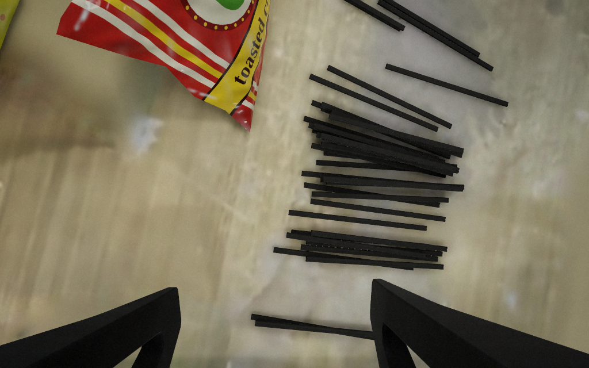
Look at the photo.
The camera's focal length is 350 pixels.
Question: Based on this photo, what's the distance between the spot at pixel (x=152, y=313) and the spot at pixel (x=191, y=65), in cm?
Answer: about 17.0 centimeters

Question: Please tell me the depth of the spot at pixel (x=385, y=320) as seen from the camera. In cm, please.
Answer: about 9.4 centimeters

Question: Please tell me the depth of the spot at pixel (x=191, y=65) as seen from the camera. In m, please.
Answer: about 0.219 meters

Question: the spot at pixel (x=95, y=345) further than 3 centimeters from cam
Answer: yes

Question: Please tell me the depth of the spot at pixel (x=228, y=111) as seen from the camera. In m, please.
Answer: about 0.262 meters

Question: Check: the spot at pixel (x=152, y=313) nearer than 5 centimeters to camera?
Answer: no

